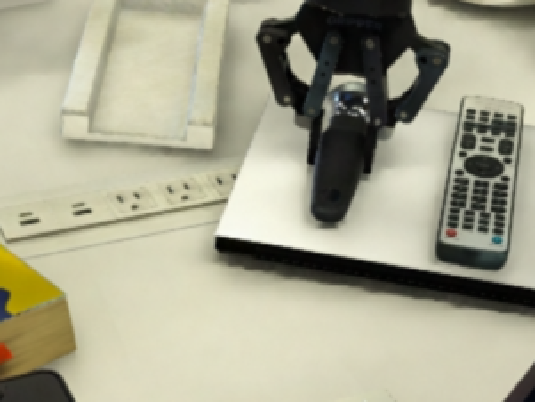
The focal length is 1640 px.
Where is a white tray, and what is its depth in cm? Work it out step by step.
Position in the image: (169, 61)
Edges: (76, 57), (221, 70)
Apparent span = √((221 − 76)² + (70 − 57)²) = 146 px
Real span ≈ 11.3 cm
Depth = focal length × real span ÷ apparent span = 1640 × 11.3 ÷ 146 = 126.9 cm
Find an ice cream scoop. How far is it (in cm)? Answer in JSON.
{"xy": [352, 125], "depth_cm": 119.2}
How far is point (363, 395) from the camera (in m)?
1.007
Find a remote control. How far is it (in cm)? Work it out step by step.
Position in the image: (466, 241)
Edges: (448, 177), (515, 188)
Apparent span = √((515 − 448)² + (188 − 177)²) = 68 px
Real span ≈ 4.8 cm
Depth = focal length × real span ÷ apparent span = 1640 × 4.8 ÷ 68 = 115.8 cm
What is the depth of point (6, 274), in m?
1.008
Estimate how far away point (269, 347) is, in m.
1.040
